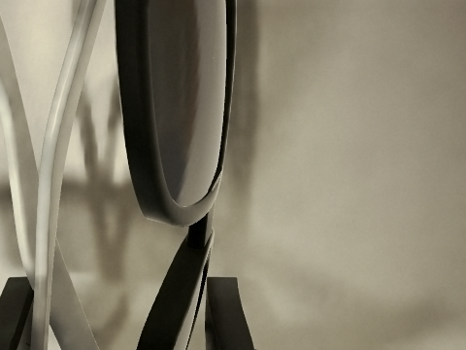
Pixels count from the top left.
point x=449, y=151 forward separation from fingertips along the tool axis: 2.7cm.
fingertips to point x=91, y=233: 3.2cm.
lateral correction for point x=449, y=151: Right.
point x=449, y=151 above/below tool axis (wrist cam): Up by 2.9cm.
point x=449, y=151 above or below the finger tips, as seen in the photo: Above.
